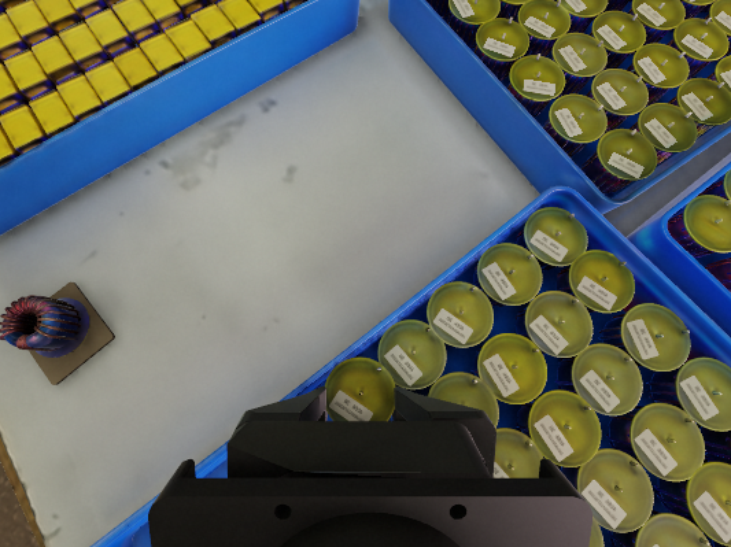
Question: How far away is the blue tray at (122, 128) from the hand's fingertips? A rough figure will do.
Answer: 22 centimeters.

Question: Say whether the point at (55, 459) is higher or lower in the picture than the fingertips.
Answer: Lower.

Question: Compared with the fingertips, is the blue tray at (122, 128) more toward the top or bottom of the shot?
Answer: Top.

